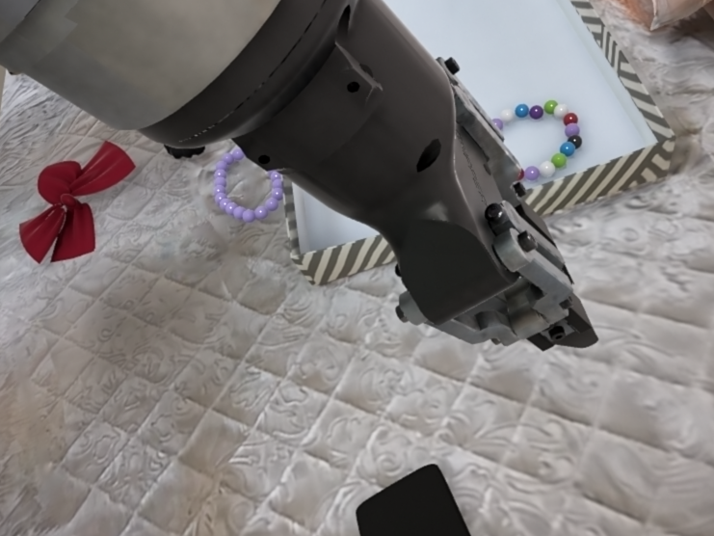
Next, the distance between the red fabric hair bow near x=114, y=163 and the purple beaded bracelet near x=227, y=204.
12.4 centimetres
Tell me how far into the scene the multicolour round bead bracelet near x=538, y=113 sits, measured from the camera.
42.8 centimetres
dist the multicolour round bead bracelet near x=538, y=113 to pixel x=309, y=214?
17.2 centimetres
